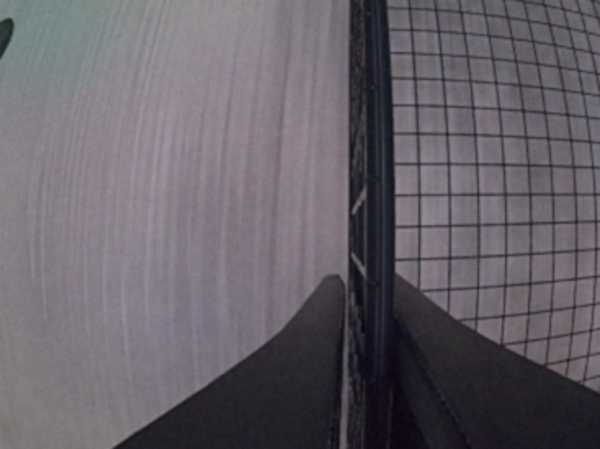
Input: Pick the farther one: pixel (380, 266) or pixel (569, 391).
Output: pixel (380, 266)
Input: Find the depth of pixel (591, 404). (in cm)
Output: 2.0 cm
Input: Report the depth value at the black wire basket seen at (376, 146). (in cm)
Output: 4.4 cm
Input: What's the straight distance from pixel (316, 311) over to the black wire basket seen at (376, 146) (cm)?
Output: 2.7 cm
Input: Under 6 cm from the camera, pixel (458, 335)? True or false?
Output: true
Input: Of pixel (316, 311) and pixel (589, 402), which lies nearer to the camera?
Output: pixel (589, 402)
Input: Estimate the camera's range to pixel (404, 301). (in cm)
Output: 5.3 cm
Input: What is the Euclidean distance between pixel (380, 266) and pixel (458, 335) (cm)?
Output: 1.3 cm
